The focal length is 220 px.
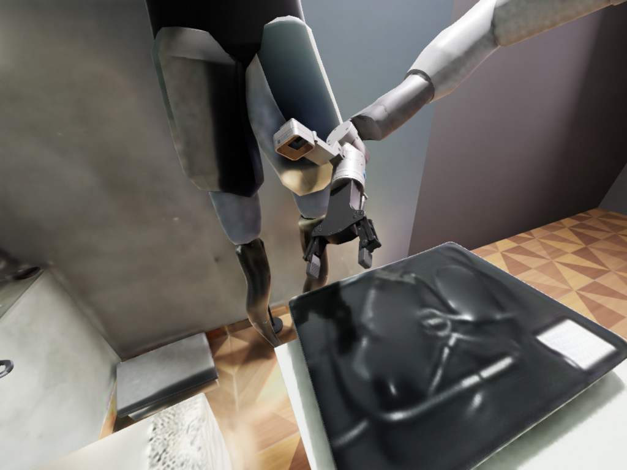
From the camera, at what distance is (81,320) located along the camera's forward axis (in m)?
0.87

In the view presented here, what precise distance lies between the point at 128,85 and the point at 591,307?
7.805 ft

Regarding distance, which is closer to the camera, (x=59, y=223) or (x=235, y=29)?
(x=235, y=29)

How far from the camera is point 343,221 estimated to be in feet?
1.00

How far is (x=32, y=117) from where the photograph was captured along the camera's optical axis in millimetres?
596

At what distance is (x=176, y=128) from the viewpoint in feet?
1.79

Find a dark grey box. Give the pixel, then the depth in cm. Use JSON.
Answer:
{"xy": [146, 371], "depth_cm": 96.8}

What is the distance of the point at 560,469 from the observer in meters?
0.21

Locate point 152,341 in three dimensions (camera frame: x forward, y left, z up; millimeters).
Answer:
(1070, 768, -511)

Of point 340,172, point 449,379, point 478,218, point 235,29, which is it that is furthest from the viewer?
point 478,218

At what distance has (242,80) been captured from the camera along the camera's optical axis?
513 mm

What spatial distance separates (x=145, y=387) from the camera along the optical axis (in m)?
0.91

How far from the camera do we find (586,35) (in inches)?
46.41

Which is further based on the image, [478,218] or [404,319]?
[478,218]

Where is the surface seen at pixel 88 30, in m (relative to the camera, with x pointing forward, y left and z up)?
(0.563, 0.566, 0.513)

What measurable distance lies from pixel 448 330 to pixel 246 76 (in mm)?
629

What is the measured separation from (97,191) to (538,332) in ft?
3.61

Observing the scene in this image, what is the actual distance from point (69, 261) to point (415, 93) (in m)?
1.16
